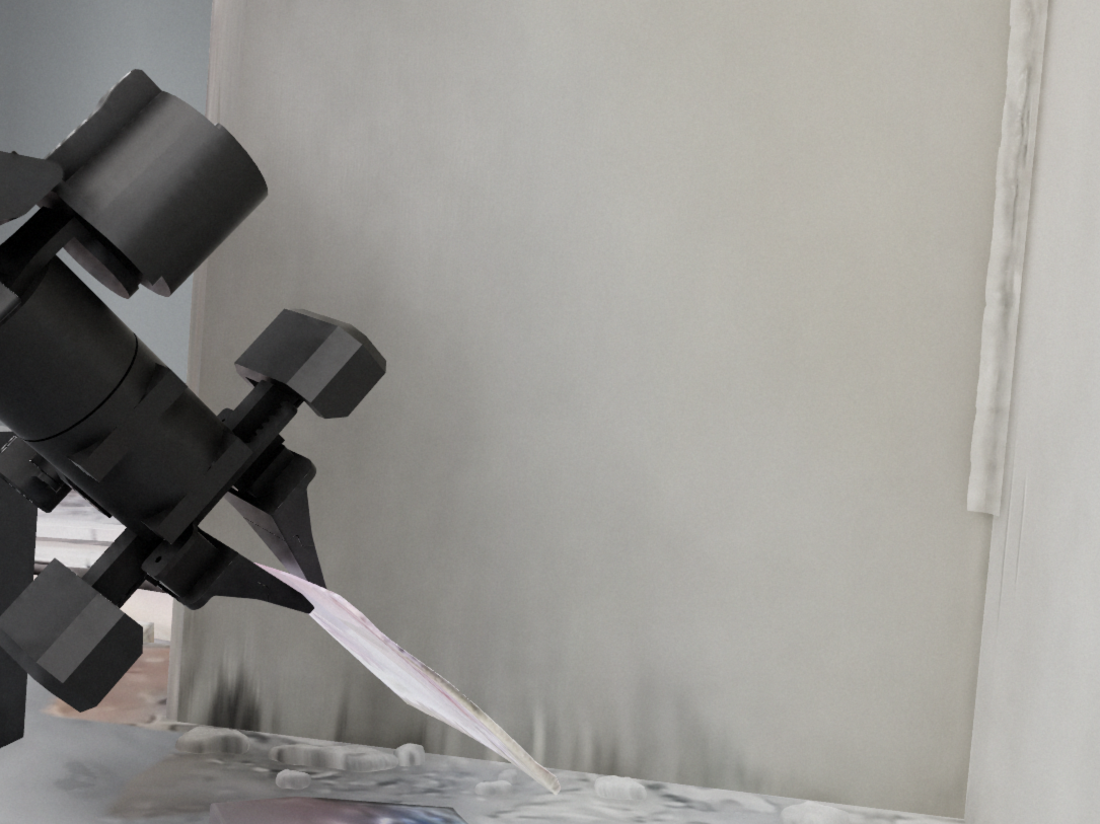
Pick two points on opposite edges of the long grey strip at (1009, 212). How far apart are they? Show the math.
Physical size ≈ 7.1 cm
Opposite edges: (1004, 270), (1016, 146)
Apparent size = √((1016 − 1004)² + (270 − 146)²) = 125 px
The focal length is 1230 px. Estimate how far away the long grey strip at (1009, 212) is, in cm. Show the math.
Distance from the camera = focal length × physical size / apparent size = 1230 × 7.1 / 125 = 69.9 cm
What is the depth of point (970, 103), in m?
0.71
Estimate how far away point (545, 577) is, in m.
0.76
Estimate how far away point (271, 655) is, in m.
0.78
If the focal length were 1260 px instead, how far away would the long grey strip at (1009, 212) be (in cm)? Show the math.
Distance from the camera = focal length × physical size / apparent size = 1260 × 7.1 / 125 = 71.6 cm
